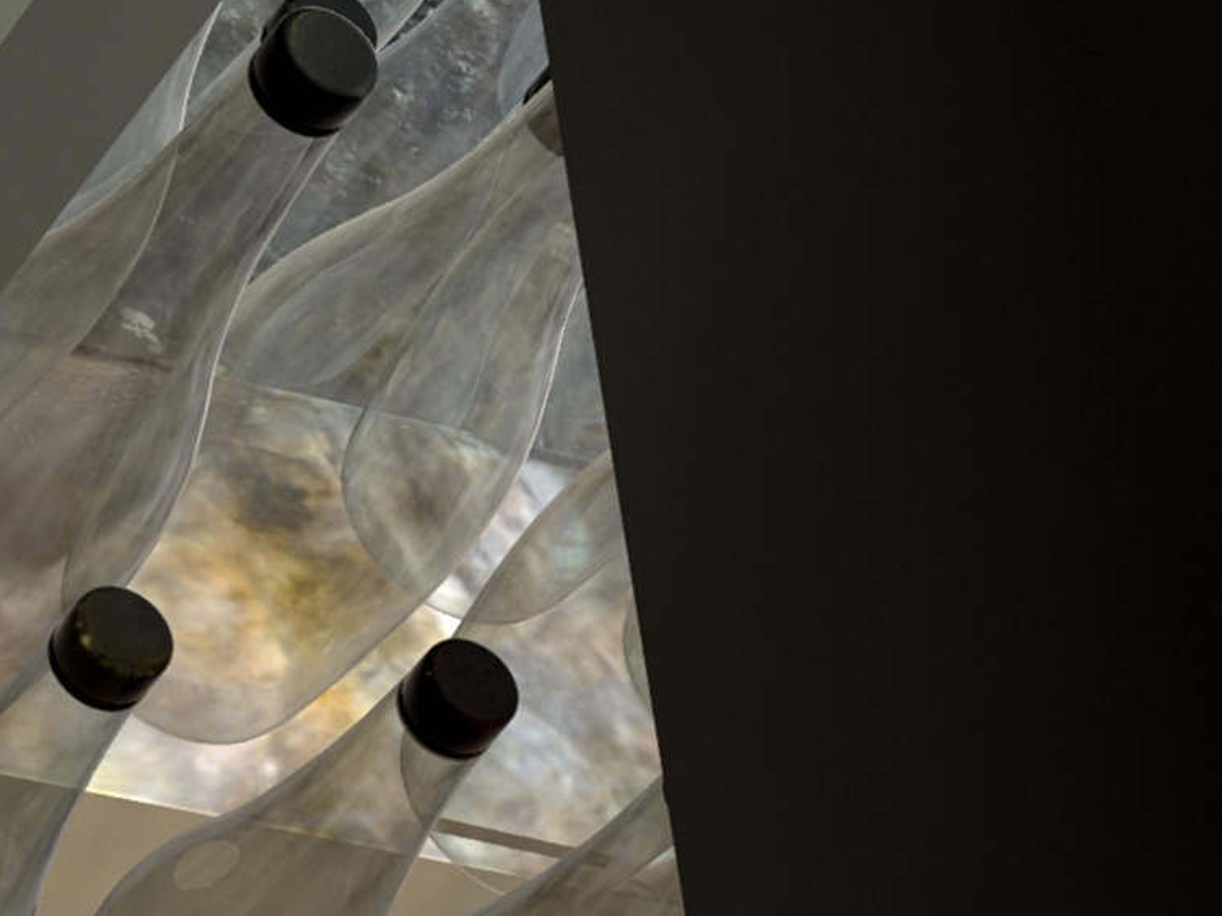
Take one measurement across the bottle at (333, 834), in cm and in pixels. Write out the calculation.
Physical size ~ 4.8 cm
Opposite edges: (289, 775), (390, 911)
Size in the image = sqrt((390 - 289)**2 + (911 - 775)**2) = 169 px
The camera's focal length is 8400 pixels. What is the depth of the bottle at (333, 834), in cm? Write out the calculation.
Depth = focal length * physical size / size in the image = 8400 * 4.8 / 169 = 238.6 cm
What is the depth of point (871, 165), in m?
1.018
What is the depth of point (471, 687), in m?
2.264
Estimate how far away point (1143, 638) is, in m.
0.940
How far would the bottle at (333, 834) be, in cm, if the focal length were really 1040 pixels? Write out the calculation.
Depth = focal length * physical size / size in the image = 1040 * 4.8 / 169 = 29.5 cm
